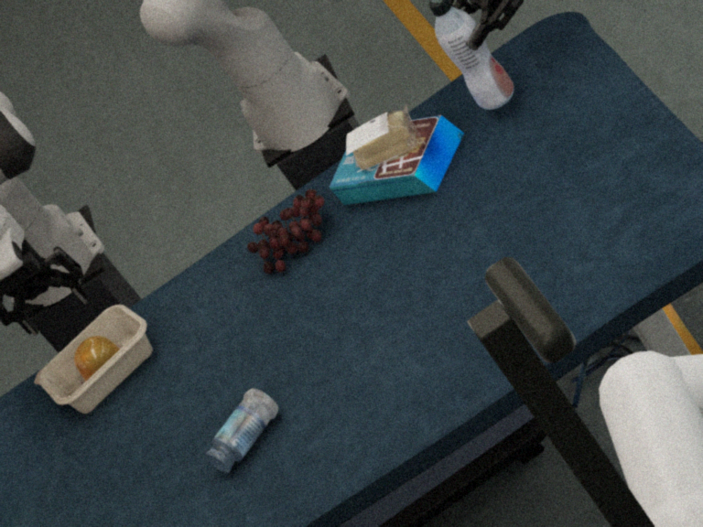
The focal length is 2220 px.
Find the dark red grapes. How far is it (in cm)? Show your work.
Position in the image: (300, 205)
Opposite edges: (259, 255), (323, 200)
Size in the image = sqrt((323 - 259)^2 + (255 - 200)^2) = 84 px
True size ≈ 13.2 cm
Depth = focal length * true size / size in the image = 2220 * 13.2 / 84 = 348.9 cm
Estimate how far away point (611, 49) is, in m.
3.472
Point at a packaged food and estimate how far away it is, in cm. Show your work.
Position in the image: (371, 139)
Opposite edges: (353, 153), (413, 123)
Size in the image = sqrt((413 - 353)^2 + (153 - 123)^2) = 67 px
True size ≈ 10.9 cm
Depth = focal length * true size / size in the image = 2220 * 10.9 / 67 = 361.2 cm
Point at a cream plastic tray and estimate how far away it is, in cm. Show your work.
Position in the image: (50, 377)
Opposite edges: (54, 401), (141, 318)
Size in the image = sqrt((141 - 54)^2 + (401 - 318)^2) = 120 px
True size ≈ 18.8 cm
Depth = focal length * true size / size in the image = 2220 * 18.8 / 120 = 347.8 cm
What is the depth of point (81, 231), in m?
3.816
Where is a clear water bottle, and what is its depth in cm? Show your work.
Position in the image: (261, 406)
Opposite edges: (231, 443), (267, 395)
Size in the image = sqrt((267 - 231)^2 + (443 - 395)^2) = 60 px
True size ≈ 9.0 cm
Depth = focal length * true size / size in the image = 2220 * 9.0 / 60 = 333.0 cm
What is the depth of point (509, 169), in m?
3.391
